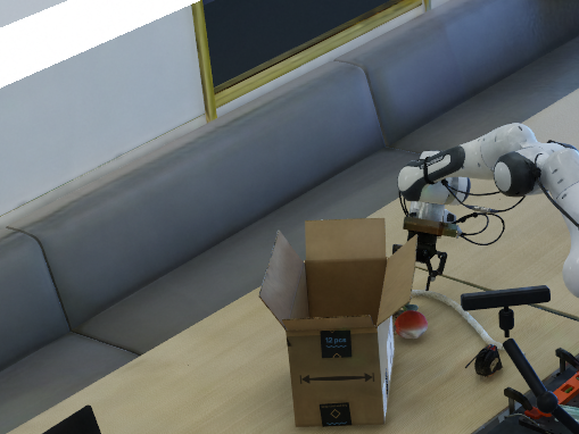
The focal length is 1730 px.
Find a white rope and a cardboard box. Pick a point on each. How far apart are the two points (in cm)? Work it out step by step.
White rope: pixel (488, 337), depth: about 429.3 cm
Cardboard box: pixel (357, 303), depth: about 423.5 cm
Offset in the image plane: about 33.6 cm
Depth offset = 429.3 - 423.5 = 5.8 cm
Distance = sqrt(offset in the image plane^2 + depth offset^2) = sqrt(33.6^2 + 5.8^2) = 34.1 cm
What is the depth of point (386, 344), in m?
4.07
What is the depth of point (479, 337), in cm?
432.9
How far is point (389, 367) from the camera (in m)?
4.14
